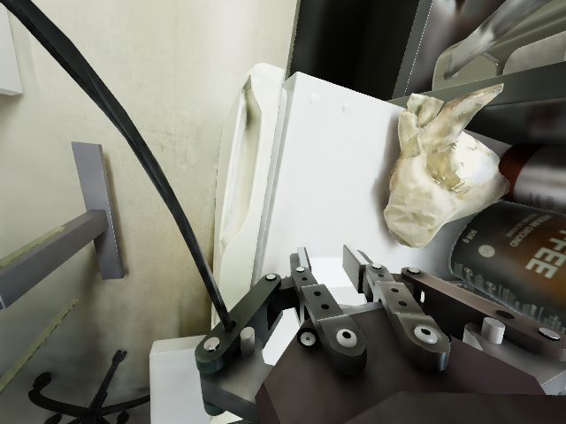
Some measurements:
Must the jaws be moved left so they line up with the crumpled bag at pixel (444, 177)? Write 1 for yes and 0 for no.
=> 0
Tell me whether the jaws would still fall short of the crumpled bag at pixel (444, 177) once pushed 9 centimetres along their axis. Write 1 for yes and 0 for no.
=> 0
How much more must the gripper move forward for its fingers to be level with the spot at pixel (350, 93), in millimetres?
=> Around 59 millimetres forward.
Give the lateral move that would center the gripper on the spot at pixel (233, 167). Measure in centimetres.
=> Should be 8.8 centimetres to the left.
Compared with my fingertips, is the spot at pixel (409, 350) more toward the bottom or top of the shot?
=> The spot at pixel (409, 350) is nearer the bottom of the shot than the fingertips.
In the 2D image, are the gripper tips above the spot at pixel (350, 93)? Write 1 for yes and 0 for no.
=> 0.
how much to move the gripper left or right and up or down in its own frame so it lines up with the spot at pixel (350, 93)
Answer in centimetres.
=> Go 3.1 centimetres to the right and 14.4 centimetres up.
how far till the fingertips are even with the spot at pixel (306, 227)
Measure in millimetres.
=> Around 68 millimetres to go.
